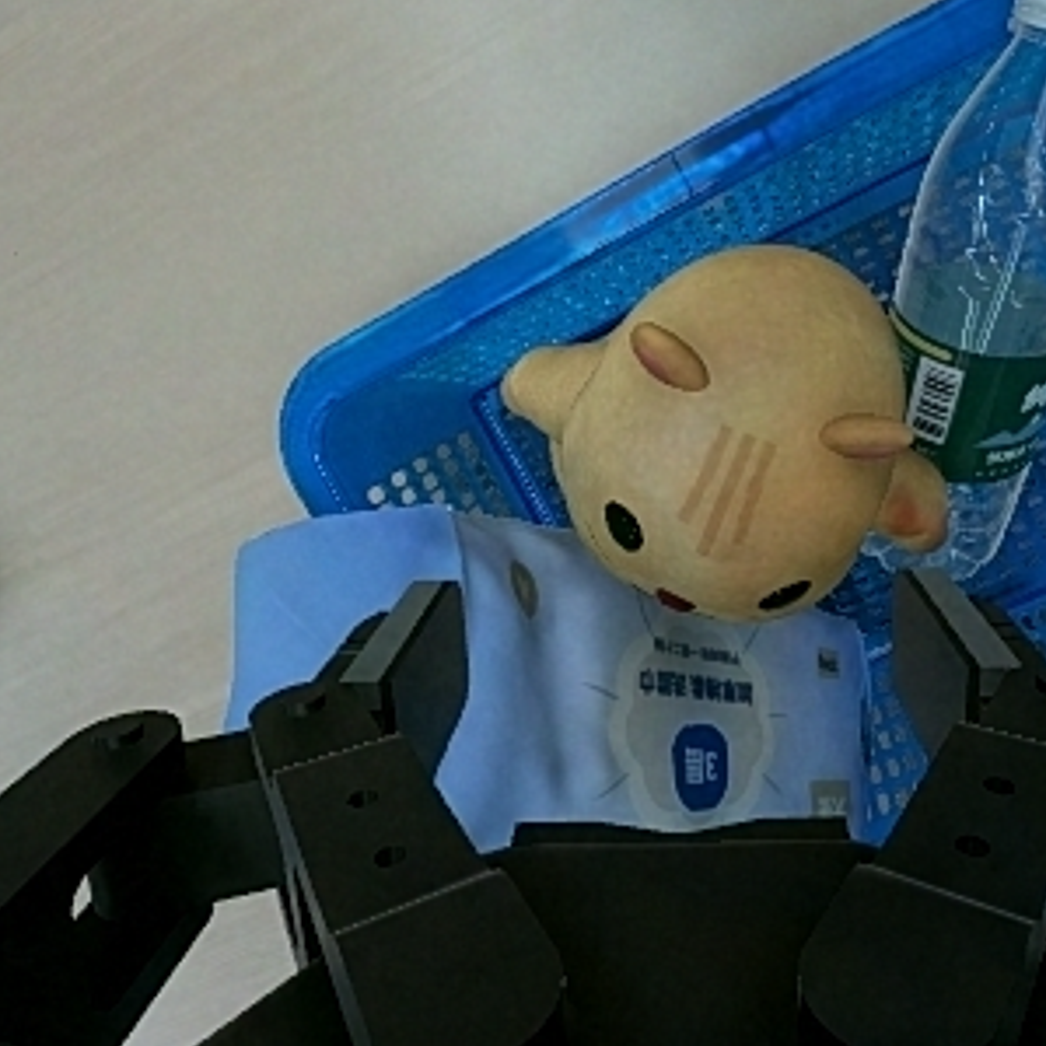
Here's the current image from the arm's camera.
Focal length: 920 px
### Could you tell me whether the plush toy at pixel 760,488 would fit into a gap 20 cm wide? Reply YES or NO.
YES

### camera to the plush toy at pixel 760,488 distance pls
From the viewpoint of this photo, the plush toy at pixel 760,488 is 22 cm away.

